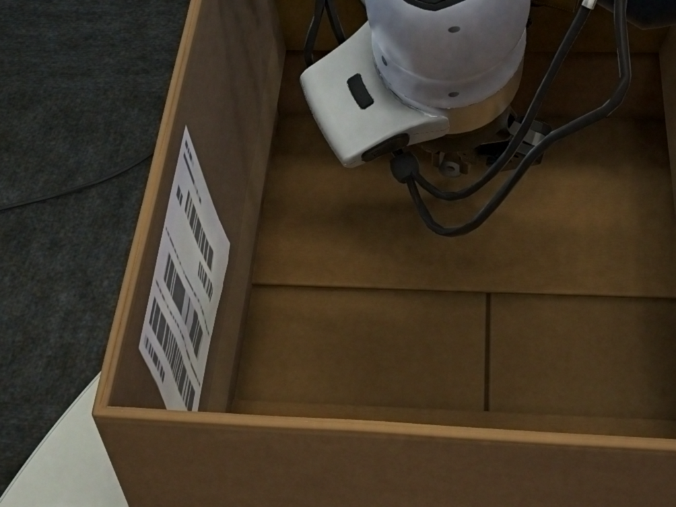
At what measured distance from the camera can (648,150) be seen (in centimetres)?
102.4

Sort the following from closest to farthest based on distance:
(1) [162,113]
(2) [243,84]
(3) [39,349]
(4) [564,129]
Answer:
(4) [564,129] < (2) [243,84] < (3) [39,349] < (1) [162,113]

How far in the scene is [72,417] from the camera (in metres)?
0.918

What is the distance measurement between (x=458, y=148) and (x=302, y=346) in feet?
0.602

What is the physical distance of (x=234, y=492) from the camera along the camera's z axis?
2.100ft

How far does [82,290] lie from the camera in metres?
1.933

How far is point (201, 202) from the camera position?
0.770 metres

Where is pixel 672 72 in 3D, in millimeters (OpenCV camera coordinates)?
(232, -126, 941)

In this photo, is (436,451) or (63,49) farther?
(63,49)

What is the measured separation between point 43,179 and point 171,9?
42.4 cm

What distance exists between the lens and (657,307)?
0.935 meters

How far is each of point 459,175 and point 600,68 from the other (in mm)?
137

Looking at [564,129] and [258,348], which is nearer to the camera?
[564,129]

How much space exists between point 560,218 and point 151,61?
136.9 cm

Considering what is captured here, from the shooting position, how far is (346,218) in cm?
100.3

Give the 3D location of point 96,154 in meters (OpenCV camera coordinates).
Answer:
(-0.376, -0.155, 2.109)

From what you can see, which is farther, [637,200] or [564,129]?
[637,200]

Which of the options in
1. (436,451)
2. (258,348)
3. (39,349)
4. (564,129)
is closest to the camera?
(436,451)

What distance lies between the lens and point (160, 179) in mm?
695

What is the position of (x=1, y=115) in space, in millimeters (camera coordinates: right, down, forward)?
(-542, -223, 2183)

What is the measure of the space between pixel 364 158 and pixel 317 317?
187 millimetres

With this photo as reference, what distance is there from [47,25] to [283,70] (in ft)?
4.530

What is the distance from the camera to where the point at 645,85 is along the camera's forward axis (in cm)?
102.0
